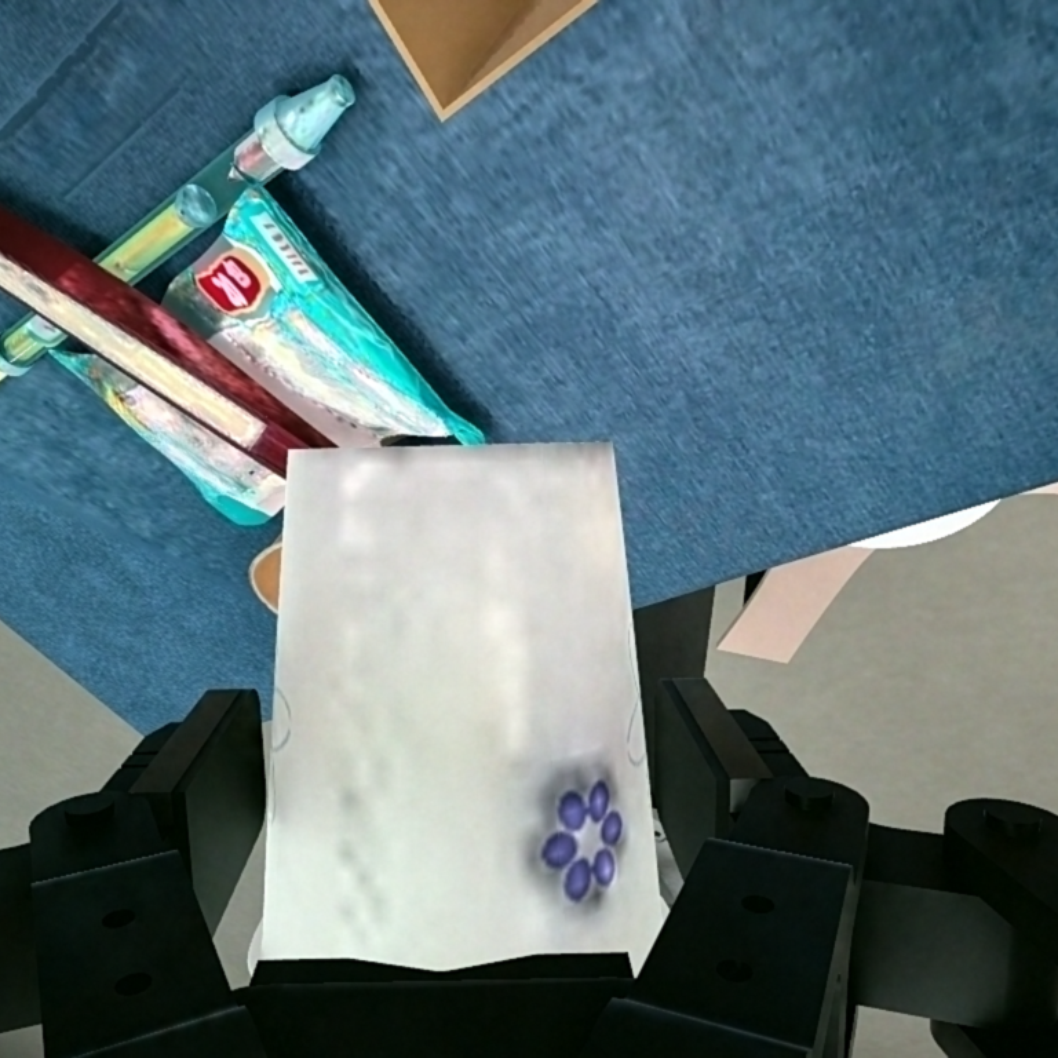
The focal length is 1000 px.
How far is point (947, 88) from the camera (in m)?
0.400
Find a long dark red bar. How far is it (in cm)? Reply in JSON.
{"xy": [11, 265], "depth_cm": 52.6}
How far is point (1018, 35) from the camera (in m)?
0.382
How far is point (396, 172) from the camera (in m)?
0.487
